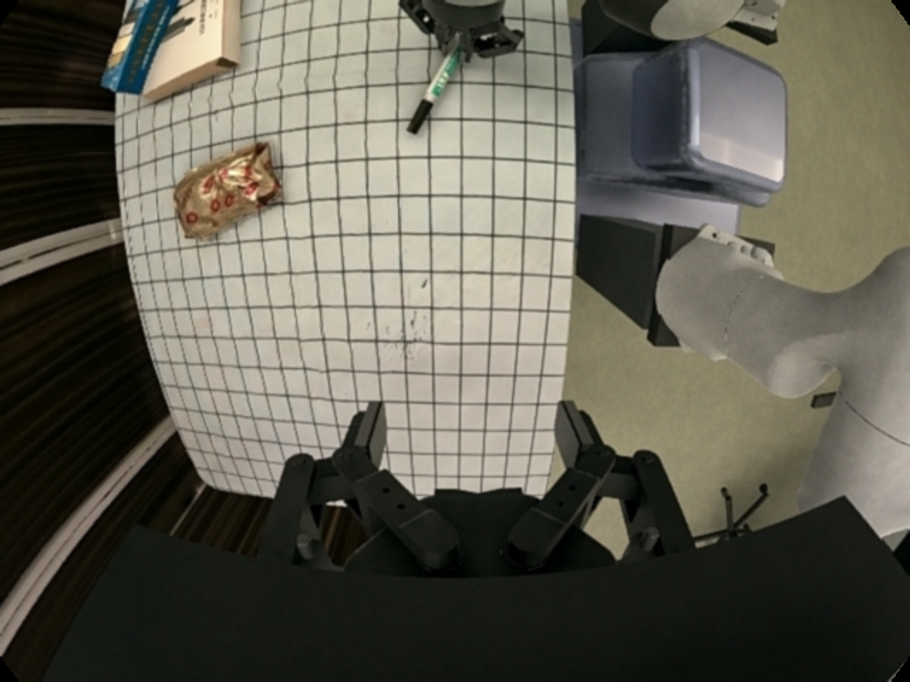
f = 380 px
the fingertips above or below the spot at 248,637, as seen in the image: above
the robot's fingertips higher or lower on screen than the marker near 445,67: lower
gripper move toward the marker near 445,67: 0.7 inches left / 10.0 inches up / 11.7 inches forward
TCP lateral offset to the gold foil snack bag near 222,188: 12.0 inches left
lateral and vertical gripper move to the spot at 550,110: 4.3 inches right / 8.2 inches up
